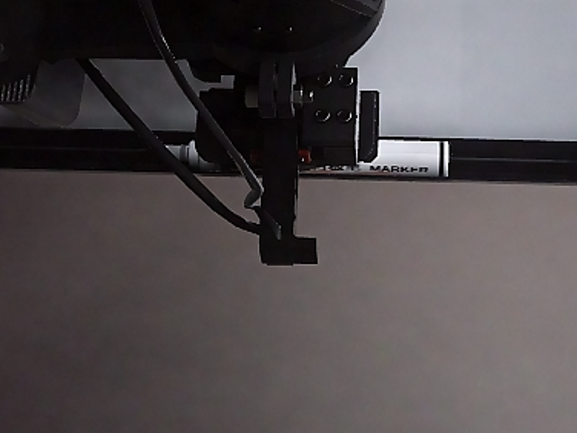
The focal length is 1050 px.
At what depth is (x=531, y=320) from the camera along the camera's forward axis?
69.10 inches

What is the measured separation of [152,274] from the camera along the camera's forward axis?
1971 millimetres

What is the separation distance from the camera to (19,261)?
2.038 metres

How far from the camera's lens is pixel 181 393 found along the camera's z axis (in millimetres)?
1563

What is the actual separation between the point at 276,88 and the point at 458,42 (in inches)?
5.45

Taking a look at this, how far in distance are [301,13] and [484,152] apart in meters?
0.166

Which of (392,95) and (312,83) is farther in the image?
(392,95)

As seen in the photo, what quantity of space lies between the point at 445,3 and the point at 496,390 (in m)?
1.197

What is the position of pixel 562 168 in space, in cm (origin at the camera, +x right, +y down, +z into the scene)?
(11.7, -2.1, 44.2)

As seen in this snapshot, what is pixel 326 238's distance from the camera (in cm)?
211.5

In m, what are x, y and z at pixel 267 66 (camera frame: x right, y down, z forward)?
(-0.006, -0.045, 0.319)

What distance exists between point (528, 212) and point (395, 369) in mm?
754

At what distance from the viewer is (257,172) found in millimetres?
421

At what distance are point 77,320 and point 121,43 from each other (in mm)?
1519

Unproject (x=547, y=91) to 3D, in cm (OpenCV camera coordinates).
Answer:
(10.9, -5.3, 43.3)

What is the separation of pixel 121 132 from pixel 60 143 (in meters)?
0.027

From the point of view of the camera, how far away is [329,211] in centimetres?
226.3

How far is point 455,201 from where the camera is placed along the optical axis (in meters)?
2.303

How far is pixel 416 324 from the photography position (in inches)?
68.92
